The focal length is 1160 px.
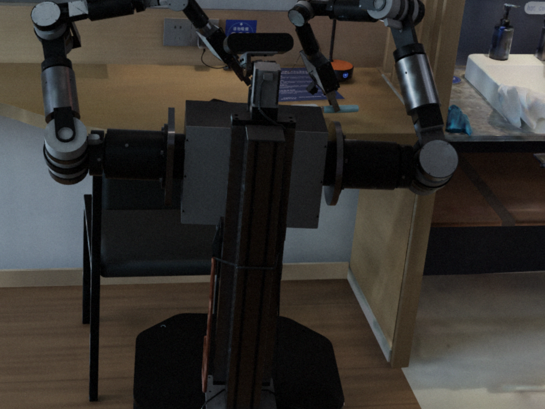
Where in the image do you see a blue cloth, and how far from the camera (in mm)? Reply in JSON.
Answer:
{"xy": [457, 122], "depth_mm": 3255}

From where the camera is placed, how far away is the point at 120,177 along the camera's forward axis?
2.741 m

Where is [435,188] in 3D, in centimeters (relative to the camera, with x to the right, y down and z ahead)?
(39.6, -3.8, 282.1)

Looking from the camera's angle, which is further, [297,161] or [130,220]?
[130,220]

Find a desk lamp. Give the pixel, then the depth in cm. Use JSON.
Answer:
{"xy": [339, 68], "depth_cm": 355.3}

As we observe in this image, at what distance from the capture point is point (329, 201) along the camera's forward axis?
2.797m

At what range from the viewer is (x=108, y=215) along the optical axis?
338.0 centimetres

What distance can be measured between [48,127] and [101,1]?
0.404 meters

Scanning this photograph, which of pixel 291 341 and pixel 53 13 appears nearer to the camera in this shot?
pixel 53 13

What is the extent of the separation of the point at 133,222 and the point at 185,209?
25.14 inches

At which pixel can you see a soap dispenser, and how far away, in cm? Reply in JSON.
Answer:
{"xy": [499, 30], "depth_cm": 364.2}

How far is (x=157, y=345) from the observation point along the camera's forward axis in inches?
119.41

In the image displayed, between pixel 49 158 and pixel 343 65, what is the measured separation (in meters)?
1.191

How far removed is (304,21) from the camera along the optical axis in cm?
308.1

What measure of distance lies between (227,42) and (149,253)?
779mm

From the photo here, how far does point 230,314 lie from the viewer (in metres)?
2.736

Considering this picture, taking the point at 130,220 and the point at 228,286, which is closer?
the point at 228,286

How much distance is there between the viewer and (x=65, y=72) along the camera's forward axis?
287.1cm

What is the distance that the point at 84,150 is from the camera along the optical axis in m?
2.692

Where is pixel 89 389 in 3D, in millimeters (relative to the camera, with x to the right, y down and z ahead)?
(-519, 524, 3289)
